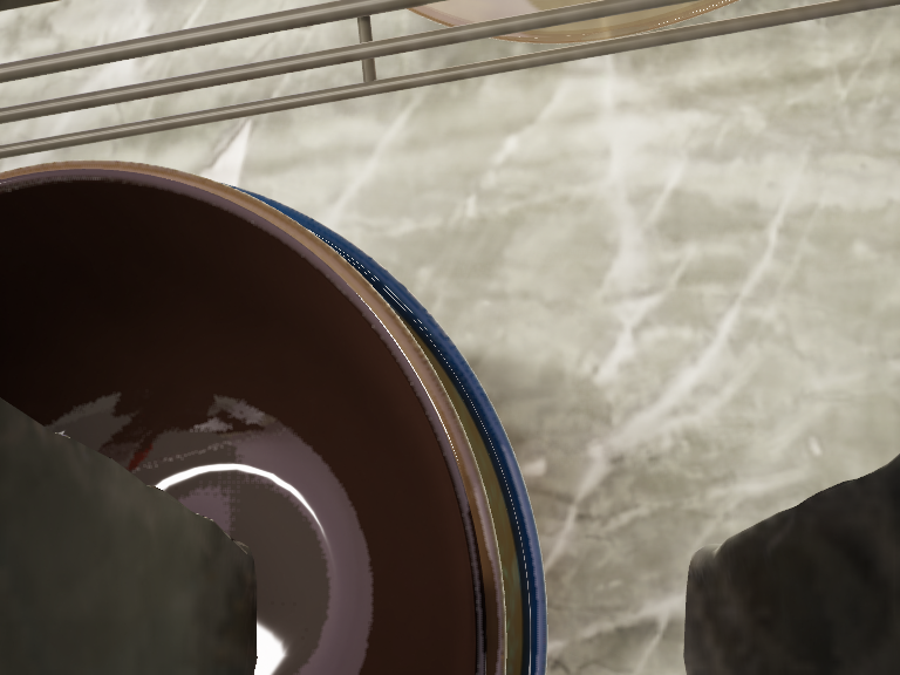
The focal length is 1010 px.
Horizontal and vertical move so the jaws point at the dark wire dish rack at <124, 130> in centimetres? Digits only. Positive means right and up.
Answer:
-7.0, +1.1
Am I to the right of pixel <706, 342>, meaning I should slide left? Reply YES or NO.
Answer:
NO.
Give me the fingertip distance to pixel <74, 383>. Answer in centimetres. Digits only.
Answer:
10.0
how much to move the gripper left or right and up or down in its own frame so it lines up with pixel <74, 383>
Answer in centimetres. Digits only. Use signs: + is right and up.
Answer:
-6.4, -2.0
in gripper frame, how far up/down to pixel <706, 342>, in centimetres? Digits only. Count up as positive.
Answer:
-3.0
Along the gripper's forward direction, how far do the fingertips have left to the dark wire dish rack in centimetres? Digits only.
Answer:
13.3
